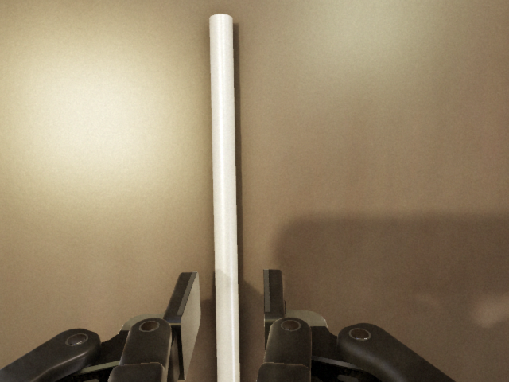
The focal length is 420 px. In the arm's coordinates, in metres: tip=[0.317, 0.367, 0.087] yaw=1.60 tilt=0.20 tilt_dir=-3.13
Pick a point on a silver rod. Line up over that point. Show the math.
Silver rod: at (224, 358)
Going straight down, the gripper lands at: (233, 285)
Offset right in the image: about -0.004 m
Offset up in the image: about -0.031 m
Image right, in the arm's axes = (cos(yaw), sin(yaw)) = (cos(1.60), sin(1.60)) = (-0.029, 1.000)
Image up, in the arm's axes = (-sin(yaw), cos(yaw)) = (-1.000, -0.029)
Move = offset right * image right + offset up * image up = -0.004 * (-0.029, 1.000) + (-0.031) * (-1.000, -0.029) = (0.031, -0.003) m
New position = tip + move = (0.317, 0.367) + (0.031, -0.003) = (0.348, 0.364) m
Length of the move = sqrt(0.031^2 + (-0.003)^2) = 0.031 m
Lined up already (within 0.02 m)? 0.031 >= 0.02, so no
